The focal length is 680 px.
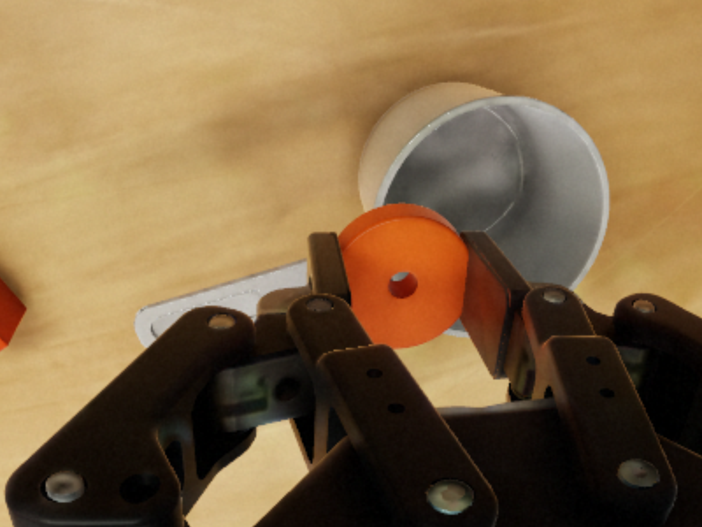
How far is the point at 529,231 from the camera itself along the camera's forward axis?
0.272 meters

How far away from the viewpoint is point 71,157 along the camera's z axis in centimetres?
24.7

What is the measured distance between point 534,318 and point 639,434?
0.041 meters

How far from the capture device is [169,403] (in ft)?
0.318

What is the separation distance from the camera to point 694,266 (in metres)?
0.320

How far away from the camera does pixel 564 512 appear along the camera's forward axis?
0.082 metres

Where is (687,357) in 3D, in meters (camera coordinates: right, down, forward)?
(0.064, 0.018, 0.118)

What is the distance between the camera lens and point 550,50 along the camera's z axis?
0.261 meters

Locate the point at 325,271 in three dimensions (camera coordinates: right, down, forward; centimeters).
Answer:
(-0.5, 0.2, 14.6)

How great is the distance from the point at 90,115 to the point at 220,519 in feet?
0.719

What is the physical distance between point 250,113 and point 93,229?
3.15 inches

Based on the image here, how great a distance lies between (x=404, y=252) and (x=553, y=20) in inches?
5.91

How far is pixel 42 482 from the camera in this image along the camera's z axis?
7.8 centimetres

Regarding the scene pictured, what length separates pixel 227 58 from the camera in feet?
0.794

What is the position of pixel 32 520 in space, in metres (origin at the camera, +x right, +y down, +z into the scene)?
(-0.038, 0.032, 0.073)

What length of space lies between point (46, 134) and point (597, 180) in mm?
206

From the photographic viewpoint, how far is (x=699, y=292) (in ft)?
1.077
